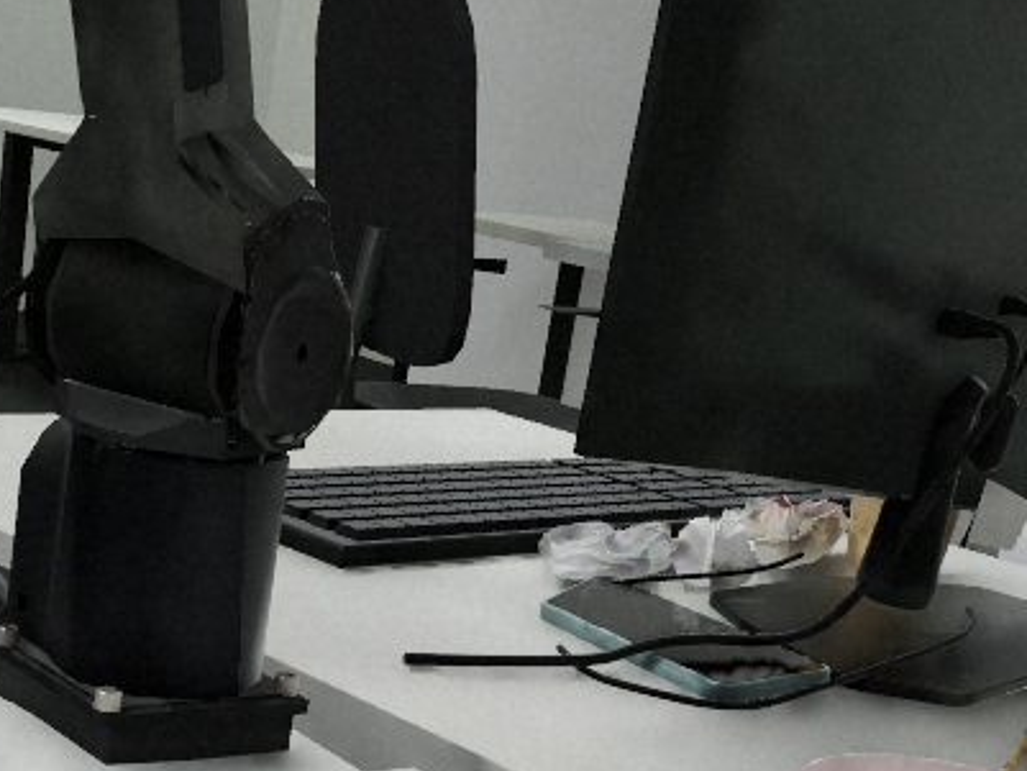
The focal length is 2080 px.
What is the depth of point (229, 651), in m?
0.68
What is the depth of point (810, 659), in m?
0.91
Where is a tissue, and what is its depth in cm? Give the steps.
Location: (697, 536)
Endpoints: (674, 547), (752, 541)
Size in the image = √((752 - 674)² + (547 - 541)²) = 78 px
True size ≈ 3.9 cm
Depth = focal length × true size / size in the image = 2080 × 3.9 / 78 = 104.0 cm
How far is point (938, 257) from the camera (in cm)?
91.5
